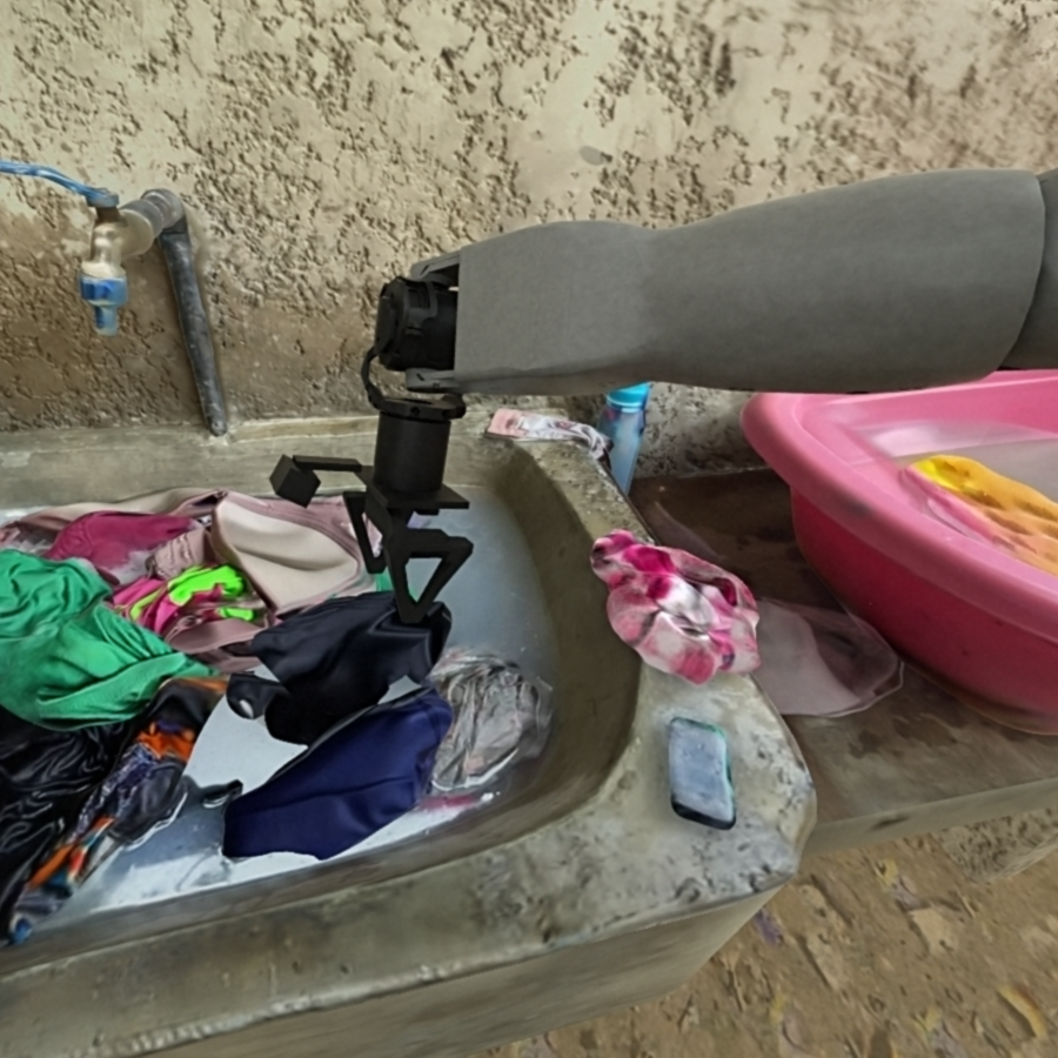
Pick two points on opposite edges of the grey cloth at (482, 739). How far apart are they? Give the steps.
Real span ≈ 10.3 cm
Opposite edges: (477, 660), (485, 786)
Span in pixels = √((485 - 477)² + (786 - 660)²) = 126 px
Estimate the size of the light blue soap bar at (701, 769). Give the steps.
Real span ≈ 6.0 cm
Opposite edges: (700, 721), (704, 825)
Span in pixels = √((704 - 700)² + (825 - 721)²) = 104 px
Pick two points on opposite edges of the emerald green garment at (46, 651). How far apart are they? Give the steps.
Real span ≈ 14.0 cm
Opposite edges: (0, 703), (115, 576)
Span in pixels = √((115 - 0)² + (703 - 576)²) = 171 px
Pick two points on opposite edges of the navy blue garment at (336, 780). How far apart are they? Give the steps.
Real span ≈ 6.8 cm
Opposite edges: (312, 743), (371, 834)
Span in pixels = √((371 - 312)² + (834 - 743)²) = 108 px
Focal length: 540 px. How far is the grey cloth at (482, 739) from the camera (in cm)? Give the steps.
Distance from the camera = focal length · real span / span in pixels = 540 · 10.3 / 126 = 44.1 cm
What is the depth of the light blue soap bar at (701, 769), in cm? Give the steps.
Distance from the camera = focal length · real span / span in pixels = 540 · 6.0 / 104 = 31.2 cm
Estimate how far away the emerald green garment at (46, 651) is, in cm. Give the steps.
Distance from the camera = focal length · real span / span in pixels = 540 · 14.0 / 171 = 44.2 cm
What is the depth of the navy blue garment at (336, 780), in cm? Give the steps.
Distance from the camera = focal length · real span / span in pixels = 540 · 6.8 / 108 = 34.0 cm
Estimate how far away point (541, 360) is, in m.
0.317
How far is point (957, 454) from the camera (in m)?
0.725
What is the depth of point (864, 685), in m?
0.499
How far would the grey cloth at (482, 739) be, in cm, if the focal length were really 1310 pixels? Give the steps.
Distance from the camera = focal length · real span / span in pixels = 1310 · 10.3 / 126 = 107.1 cm
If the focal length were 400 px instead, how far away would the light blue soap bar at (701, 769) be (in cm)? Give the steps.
Distance from the camera = focal length · real span / span in pixels = 400 · 6.0 / 104 = 23.1 cm
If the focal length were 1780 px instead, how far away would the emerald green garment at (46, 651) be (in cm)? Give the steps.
Distance from the camera = focal length · real span / span in pixels = 1780 · 14.0 / 171 = 145.7 cm
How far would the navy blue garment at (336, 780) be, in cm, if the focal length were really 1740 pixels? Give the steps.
Distance from the camera = focal length · real span / span in pixels = 1740 · 6.8 / 108 = 109.6 cm
